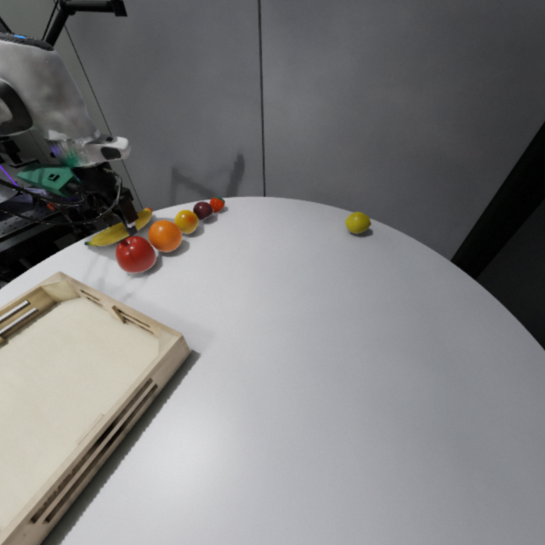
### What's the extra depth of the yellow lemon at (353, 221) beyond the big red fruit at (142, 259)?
3.9 inches

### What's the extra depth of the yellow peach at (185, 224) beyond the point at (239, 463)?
11.6 inches

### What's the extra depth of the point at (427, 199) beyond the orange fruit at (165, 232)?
19.2 inches

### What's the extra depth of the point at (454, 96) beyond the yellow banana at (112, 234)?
8.4 inches

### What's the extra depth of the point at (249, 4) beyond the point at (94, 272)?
13.9 inches

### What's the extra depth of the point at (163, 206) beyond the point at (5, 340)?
58.8 inches

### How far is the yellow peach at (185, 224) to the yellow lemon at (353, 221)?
16.1 inches

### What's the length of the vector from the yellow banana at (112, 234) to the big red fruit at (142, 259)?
6.3 inches

